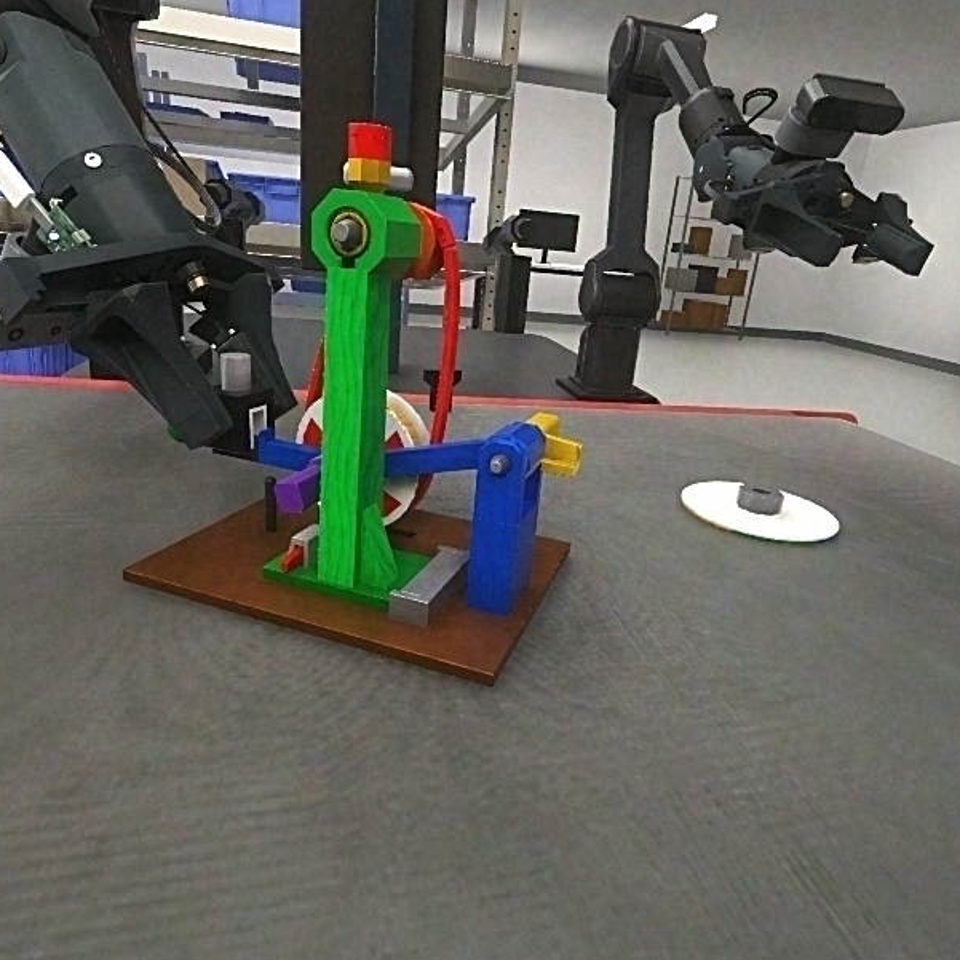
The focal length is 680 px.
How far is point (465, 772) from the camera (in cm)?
22.0
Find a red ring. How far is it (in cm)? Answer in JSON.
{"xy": [452, 315], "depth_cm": 31.0}
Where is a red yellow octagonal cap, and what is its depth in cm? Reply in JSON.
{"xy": [374, 171], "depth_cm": 26.0}
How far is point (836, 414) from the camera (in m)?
0.853
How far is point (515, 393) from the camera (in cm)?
90.1
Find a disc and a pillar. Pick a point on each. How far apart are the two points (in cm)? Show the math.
Disc: at (785, 515), depth ≈ 46.4 cm
Pillar: at (361, 400), depth ≈ 27.6 cm
Gap across the image ≈ 26.0 cm
Depth gap = 46.4 − 27.6 = 18.8 cm
Straight-line distance = √(gap across the image² + depth gap²) = √(26.0² + 18.8²) = 32.1 cm
